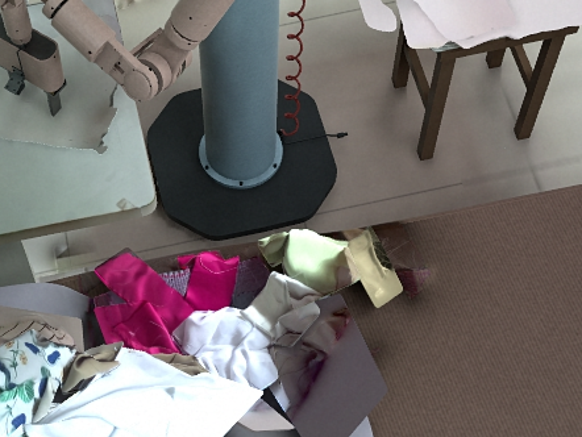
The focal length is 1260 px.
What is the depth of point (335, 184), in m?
3.181
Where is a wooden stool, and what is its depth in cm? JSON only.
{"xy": [433, 98], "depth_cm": 295.2}
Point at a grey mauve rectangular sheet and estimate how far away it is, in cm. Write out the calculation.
Location: (314, 369)
Opposite edges: (282, 408), (369, 351)
Apparent span = √((369 - 282)² + (408 - 351)²) = 104 px
Real span ≈ 20.9 cm
Distance from the camera = focal length · real span / apparent span = 1260 · 20.9 / 104 = 253.2 cm
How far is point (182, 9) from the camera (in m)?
2.038
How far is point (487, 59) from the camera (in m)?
3.297
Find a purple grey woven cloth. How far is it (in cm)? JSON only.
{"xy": [253, 266], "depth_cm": 262.0}
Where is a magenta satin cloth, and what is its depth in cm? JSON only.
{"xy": [140, 331], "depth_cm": 255.4}
